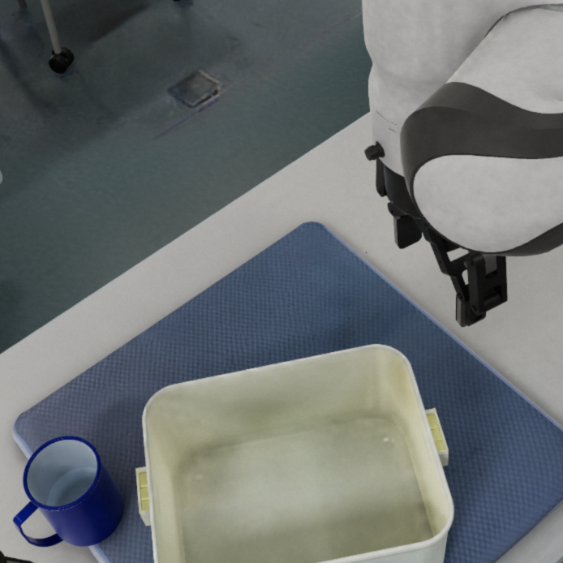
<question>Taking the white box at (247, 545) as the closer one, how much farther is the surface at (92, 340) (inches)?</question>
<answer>About 7.8in</answer>
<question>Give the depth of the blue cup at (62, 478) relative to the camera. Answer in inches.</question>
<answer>About 38.3in</answer>
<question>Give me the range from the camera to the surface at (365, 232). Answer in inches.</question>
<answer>About 46.7in</answer>
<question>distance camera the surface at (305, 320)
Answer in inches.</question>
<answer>About 42.9in</answer>
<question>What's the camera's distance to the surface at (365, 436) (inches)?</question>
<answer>About 39.0in</answer>
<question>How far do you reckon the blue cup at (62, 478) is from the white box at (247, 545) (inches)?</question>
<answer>About 7.6in</answer>
